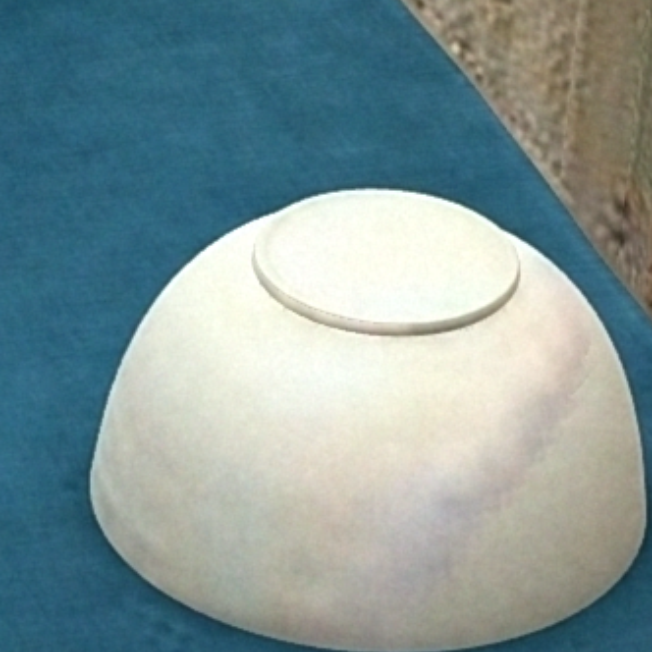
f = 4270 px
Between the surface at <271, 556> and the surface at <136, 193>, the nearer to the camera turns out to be the surface at <271, 556>.
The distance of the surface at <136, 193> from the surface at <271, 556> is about 17.9 cm.
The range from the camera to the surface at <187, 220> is 99.4 cm.
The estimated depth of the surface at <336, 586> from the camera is 84.4 cm.
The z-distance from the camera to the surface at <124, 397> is 87.6 cm.
